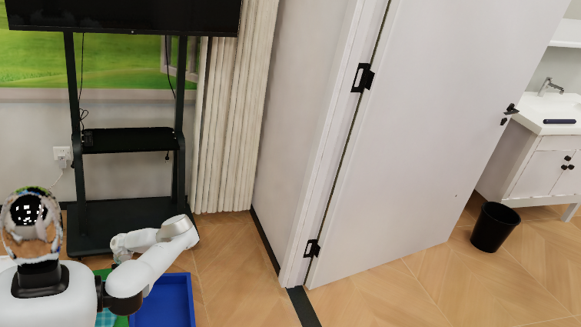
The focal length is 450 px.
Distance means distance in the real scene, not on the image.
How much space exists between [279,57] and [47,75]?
117.1 cm

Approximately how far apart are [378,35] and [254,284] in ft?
4.58

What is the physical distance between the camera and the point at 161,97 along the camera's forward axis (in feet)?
7.95

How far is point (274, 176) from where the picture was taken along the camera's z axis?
250.5cm

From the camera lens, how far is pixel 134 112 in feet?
7.92

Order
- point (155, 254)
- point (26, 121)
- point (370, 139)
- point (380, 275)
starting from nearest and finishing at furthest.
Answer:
1. point (155, 254)
2. point (370, 139)
3. point (26, 121)
4. point (380, 275)

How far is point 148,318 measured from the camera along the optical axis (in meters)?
2.07

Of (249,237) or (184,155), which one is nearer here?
(184,155)

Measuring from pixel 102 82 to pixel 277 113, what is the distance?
92.2 centimetres

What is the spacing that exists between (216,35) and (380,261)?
1588 millimetres

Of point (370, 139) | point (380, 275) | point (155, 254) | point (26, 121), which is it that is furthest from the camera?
point (380, 275)

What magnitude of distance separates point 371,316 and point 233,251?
82.8 cm

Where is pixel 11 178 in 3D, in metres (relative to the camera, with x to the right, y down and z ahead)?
(-1.535, 0.084, 2.366)

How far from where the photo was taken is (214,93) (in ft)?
7.75

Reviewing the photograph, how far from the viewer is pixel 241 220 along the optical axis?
2828 millimetres

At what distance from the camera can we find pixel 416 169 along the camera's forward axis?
7.718 feet

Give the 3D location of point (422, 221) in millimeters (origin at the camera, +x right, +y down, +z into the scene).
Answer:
(766, 344, 2710)

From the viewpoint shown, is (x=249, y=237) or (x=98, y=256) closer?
(x=98, y=256)

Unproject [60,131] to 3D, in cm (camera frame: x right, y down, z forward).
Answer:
(-122.9, -16.9, 232.3)

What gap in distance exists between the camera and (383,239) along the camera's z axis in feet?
8.45

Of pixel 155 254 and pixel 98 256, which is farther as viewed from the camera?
pixel 98 256

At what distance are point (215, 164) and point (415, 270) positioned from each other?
1.35 m

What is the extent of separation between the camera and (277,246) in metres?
2.50
